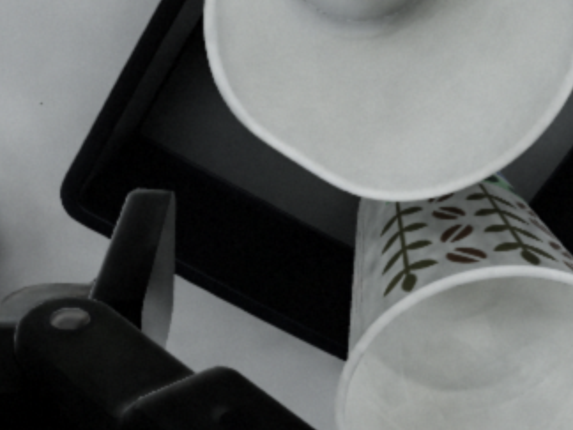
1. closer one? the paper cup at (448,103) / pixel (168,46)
Looks like the paper cup at (448,103).
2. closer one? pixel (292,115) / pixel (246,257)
Looks like pixel (292,115).
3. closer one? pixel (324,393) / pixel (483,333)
Looks like pixel (483,333).
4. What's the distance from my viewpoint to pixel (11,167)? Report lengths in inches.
Looks like 15 inches.
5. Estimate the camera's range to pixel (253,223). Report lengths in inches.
Close to 14 inches.
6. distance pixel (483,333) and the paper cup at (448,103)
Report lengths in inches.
Roughly 5 inches in a straight line.
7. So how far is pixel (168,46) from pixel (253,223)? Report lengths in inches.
It's about 3 inches.
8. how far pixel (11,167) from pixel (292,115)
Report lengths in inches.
Looks like 6 inches.
